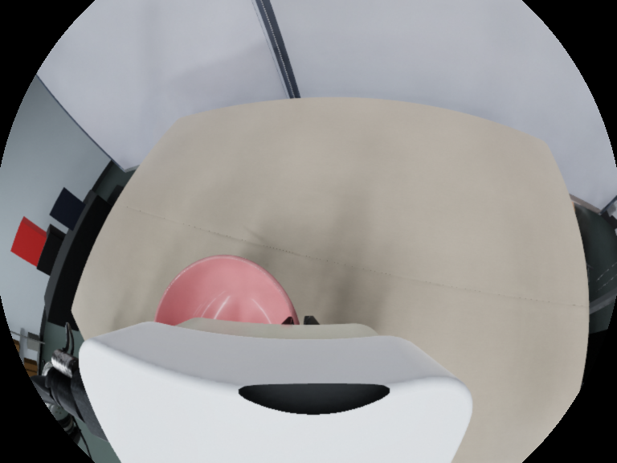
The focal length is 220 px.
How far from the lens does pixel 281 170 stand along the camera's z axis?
37.1cm

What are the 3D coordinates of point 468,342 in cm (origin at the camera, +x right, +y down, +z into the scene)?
(18.9, 13.1, 18.3)

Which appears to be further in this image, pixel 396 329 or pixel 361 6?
pixel 361 6

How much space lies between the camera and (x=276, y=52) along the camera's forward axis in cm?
49.7

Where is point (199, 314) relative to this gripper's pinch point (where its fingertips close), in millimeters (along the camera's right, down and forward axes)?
(-98, 20, 44)

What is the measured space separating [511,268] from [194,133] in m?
0.785

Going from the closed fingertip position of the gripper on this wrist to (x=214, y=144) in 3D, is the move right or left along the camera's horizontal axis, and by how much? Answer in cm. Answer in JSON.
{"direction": "left", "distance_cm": 22.6}

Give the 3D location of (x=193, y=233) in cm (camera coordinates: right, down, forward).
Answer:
(-20.6, 0.4, 35.1)

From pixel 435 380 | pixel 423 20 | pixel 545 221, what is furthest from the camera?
pixel 423 20

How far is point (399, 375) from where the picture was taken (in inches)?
0.54

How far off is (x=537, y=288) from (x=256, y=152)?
1.800 feet

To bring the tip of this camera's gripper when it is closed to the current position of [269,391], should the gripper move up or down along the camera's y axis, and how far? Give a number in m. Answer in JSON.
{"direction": "up", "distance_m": 0.047}

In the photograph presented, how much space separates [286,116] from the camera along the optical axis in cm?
45.8

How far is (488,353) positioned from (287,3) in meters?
0.809

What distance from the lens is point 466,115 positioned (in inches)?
13.85

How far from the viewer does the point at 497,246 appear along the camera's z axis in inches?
8.77

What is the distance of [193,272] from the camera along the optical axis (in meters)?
0.164

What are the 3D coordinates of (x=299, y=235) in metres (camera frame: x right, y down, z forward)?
(-0.013, 0.006, 0.301)

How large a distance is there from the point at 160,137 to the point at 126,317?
99.5 centimetres

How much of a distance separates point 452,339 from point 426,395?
0.265 meters

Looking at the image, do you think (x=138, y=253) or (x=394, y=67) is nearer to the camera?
(x=138, y=253)

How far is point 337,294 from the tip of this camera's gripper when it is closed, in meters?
0.123

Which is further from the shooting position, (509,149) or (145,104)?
(145,104)

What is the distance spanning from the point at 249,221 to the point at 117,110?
1.160m

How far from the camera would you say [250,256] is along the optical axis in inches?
11.93

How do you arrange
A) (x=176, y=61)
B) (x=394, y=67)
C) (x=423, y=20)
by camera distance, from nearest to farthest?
(x=423, y=20) < (x=394, y=67) < (x=176, y=61)

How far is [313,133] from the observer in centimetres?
40.3
